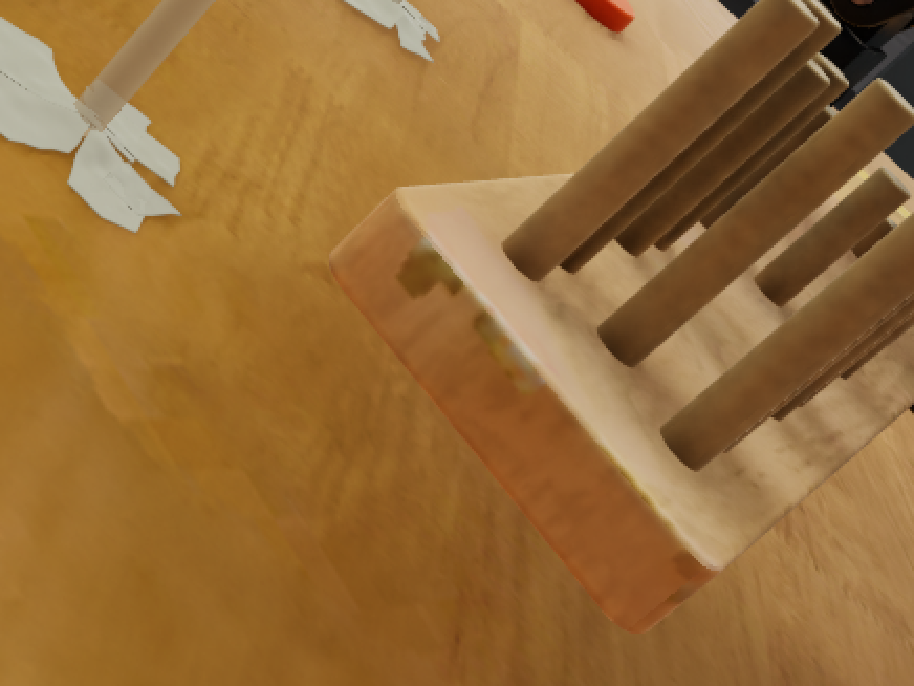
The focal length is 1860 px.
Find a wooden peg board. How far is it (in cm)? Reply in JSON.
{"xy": [692, 355], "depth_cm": 23.2}
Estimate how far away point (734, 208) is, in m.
0.20
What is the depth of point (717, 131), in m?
0.21
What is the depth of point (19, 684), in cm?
21.2
